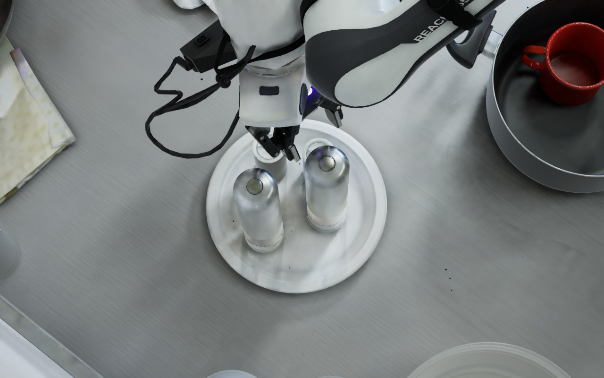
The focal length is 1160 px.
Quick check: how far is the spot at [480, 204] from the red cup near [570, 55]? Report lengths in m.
Roughly 0.24 metres.
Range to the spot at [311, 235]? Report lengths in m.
Estimated at 1.48 metres.
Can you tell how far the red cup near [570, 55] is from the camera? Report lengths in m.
The camera is 1.54 metres from the red cup near [570, 55].
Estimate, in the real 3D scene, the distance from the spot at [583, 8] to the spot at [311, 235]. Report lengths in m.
That's roughly 0.46 metres.
